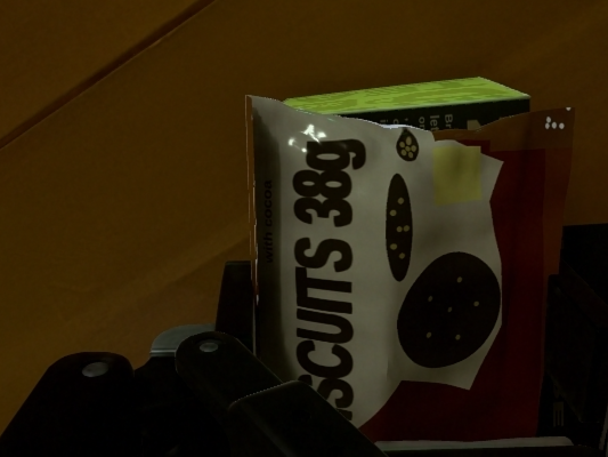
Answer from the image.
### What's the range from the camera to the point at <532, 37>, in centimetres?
Roughly 24.0 cm.

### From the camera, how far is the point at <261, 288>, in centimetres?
15.3 cm or so.

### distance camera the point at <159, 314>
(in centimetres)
I'd estimate 28.1 cm.

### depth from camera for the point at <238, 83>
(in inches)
Roughly 10.0 in from the viewpoint.

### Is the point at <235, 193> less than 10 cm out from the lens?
no

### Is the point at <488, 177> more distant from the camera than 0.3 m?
no

